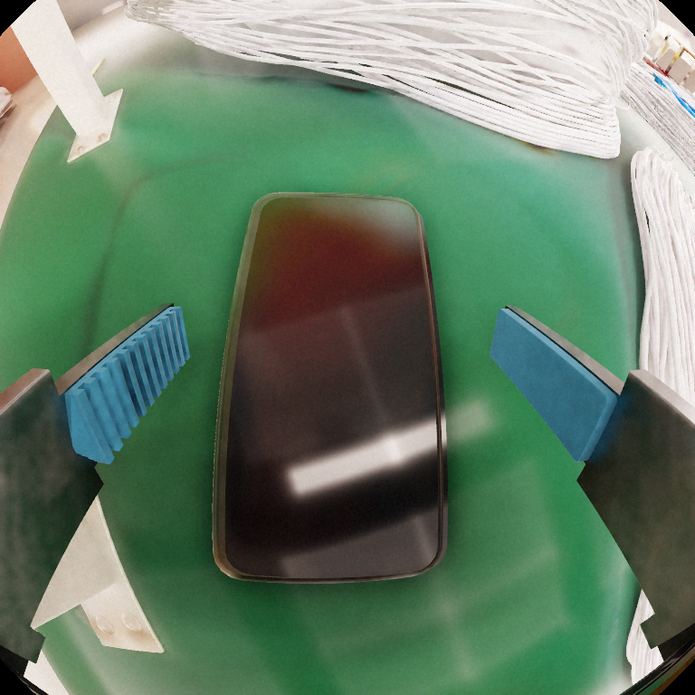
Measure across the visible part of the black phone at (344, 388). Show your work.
Real span ≈ 8.1 cm
Edges: (220, 388), (443, 388)
Apparent span = 443 − 220 = 223 px
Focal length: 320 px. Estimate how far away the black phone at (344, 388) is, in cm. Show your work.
Distance = focal length × real span ÷ apparent span = 320 × 8.1 ÷ 223 = 11.6 cm
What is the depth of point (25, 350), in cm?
11.6
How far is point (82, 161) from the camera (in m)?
0.155
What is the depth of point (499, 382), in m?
0.123
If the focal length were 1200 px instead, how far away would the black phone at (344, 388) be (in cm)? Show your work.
Distance = focal length × real span ÷ apparent span = 1200 × 8.1 ÷ 223 = 43.6 cm
